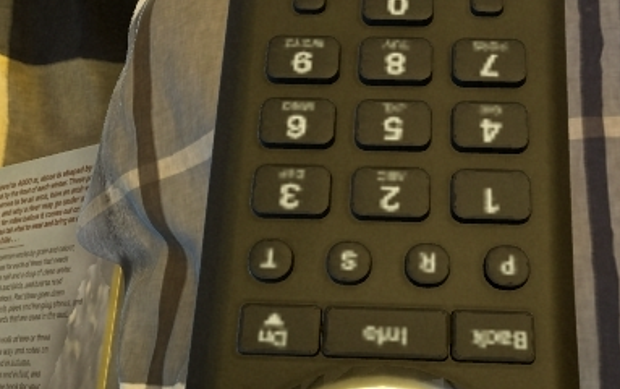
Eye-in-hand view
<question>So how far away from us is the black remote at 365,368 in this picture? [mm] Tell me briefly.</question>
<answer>The distance between the lens and the black remote at 365,368 is 91 mm.</answer>
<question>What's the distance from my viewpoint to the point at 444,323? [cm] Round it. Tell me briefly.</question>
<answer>From where the picture was taken, the point at 444,323 is about 9 cm away.</answer>
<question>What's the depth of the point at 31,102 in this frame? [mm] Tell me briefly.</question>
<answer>Relative to the camera, the point at 31,102 sits at a depth of 397 mm.</answer>
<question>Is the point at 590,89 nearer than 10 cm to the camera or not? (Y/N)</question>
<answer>N</answer>
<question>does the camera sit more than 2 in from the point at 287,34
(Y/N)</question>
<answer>Y</answer>
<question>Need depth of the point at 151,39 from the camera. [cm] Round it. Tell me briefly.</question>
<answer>In camera coordinates, the point at 151,39 has a depth of 27 cm.</answer>
